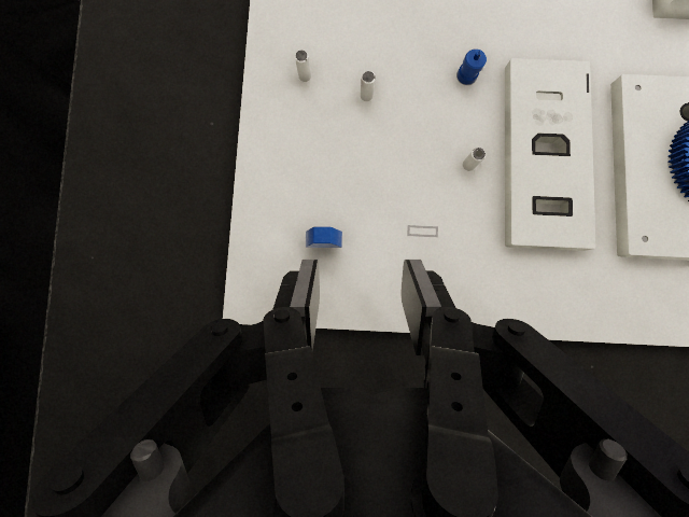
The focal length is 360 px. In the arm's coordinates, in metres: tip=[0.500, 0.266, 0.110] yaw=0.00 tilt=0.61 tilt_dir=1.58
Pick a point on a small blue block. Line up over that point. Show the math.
Small blue block: pixel (333, 235)
Going straight down, the gripper lands at: (357, 288)
Gap right in the image ~ -0.013 m
Gap up in the image ~ 0.027 m
Image right, in the arm's axes = (cos(yaw), sin(yaw)) = (cos(0.00), sin(0.00)) = (1.000, 0.000)
Image up, in the arm's axes = (-sin(yaw), cos(yaw)) = (0.000, 1.000)
Move = gap right * image right + gap up * image up = -0.013 * (1.000, 0.000) + 0.027 * (0.000, 1.000) = (-0.013, 0.027) m
Goal = tip + move = (0.500, 0.266) + (-0.013, 0.027) = (0.487, 0.293) m
Length of the move = sqrt((-0.013)**2 + 0.027**2) = 0.030 m
Already lined up (within 0.02 m)? 0.030 >= 0.02, so no
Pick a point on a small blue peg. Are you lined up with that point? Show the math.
Small blue peg: pixel (468, 72)
Going straight down, the gripper lands at: (357, 288)
Gap right in the image ~ 0.066 m
Gap up in the image ~ 0.126 m
Image right, in the arm's axes = (cos(yaw), sin(yaw)) = (cos(0.00), sin(0.00)) = (1.000, 0.000)
Image up, in the arm's axes = (-sin(yaw), cos(yaw)) = (0.000, 1.000)
Move = gap right * image right + gap up * image up = 0.066 * (1.000, 0.000) + 0.126 * (0.000, 1.000) = (0.066, 0.126) m
Goal = tip + move = (0.500, 0.266) + (0.066, 0.126) = (0.566, 0.392) m
Length of the move = sqrt(0.066**2 + 0.126**2) = 0.142 m
Lined up (within 0.02 m)? 0.142 >= 0.02, so no
